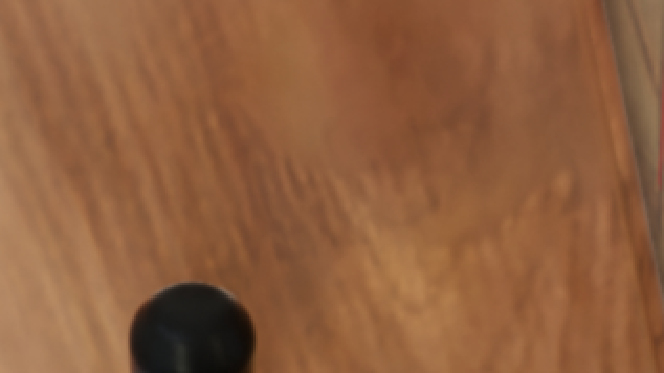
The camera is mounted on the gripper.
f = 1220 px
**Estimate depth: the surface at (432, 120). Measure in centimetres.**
The depth is 23.2 cm.

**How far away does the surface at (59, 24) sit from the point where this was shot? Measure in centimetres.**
Estimated at 21.4 cm.

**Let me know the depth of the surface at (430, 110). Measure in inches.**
Approximately 9.1 in.

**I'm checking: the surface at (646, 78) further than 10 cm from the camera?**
Yes

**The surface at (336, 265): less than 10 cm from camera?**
No

